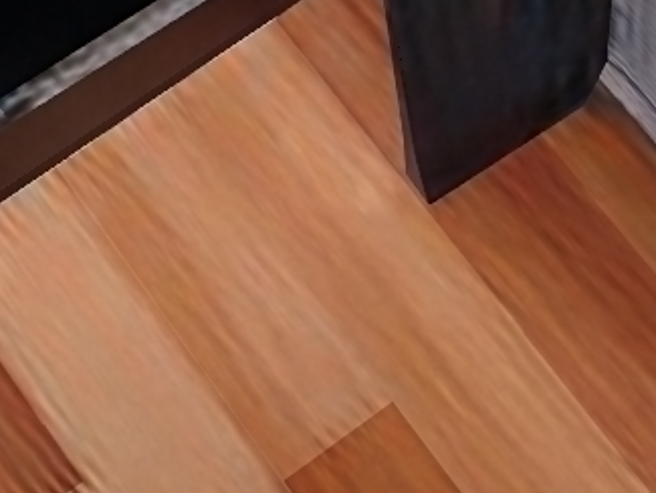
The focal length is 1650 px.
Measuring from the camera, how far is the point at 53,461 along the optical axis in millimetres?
349

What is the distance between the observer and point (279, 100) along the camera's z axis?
0.372 metres

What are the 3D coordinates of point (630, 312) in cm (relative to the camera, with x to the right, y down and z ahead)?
(6.4, 1.4, 34.4)

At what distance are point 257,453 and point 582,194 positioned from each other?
0.291 ft

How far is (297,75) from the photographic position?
373mm

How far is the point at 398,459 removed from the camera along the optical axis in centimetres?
34.0

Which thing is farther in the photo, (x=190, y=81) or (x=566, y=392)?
(x=190, y=81)

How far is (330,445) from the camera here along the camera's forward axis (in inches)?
13.50

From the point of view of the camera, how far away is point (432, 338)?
0.348 m

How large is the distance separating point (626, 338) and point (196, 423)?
9.2 centimetres

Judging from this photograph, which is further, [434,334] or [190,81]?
[190,81]

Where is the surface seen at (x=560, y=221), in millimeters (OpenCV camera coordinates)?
(50, -5, 353)

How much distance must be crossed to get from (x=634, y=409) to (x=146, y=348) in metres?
0.104

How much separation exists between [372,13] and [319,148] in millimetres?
35

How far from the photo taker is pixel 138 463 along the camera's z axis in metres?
0.347

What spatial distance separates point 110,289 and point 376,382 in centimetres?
6.2

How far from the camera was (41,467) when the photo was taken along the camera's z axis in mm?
349

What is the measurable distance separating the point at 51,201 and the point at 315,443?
0.081 m

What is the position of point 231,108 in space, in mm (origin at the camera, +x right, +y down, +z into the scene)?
(-21, -31, 372)

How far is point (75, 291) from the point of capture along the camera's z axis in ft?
1.187
